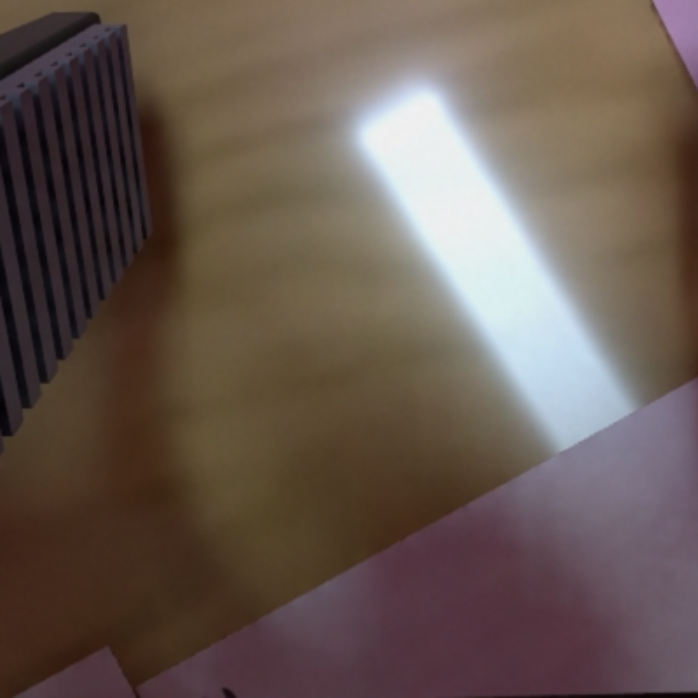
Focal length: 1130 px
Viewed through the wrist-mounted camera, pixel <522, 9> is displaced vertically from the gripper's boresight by 8 mm up.
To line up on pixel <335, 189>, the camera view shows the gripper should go down.
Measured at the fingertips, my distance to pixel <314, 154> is 23 mm.
